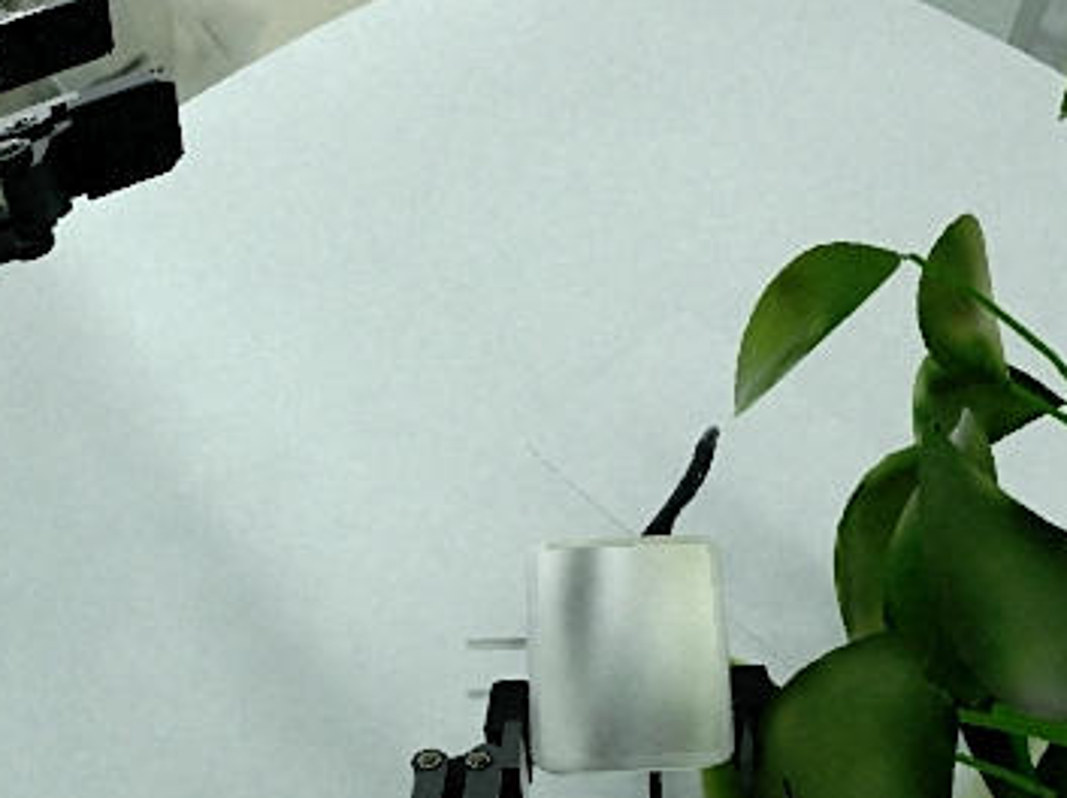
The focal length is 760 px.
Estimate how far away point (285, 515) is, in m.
0.33
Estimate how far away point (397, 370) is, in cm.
36.4
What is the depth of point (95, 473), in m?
0.34
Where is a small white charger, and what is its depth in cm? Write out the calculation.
Position in the image: (654, 612)
Edge pixels: (591, 538), (605, 773)
Size in the image = √((605 - 591)² + (773 - 538)²) = 235 px
True size ≈ 5.4 cm
Depth = focal length × true size / size in the image = 760 × 5.4 / 235 = 17.5 cm
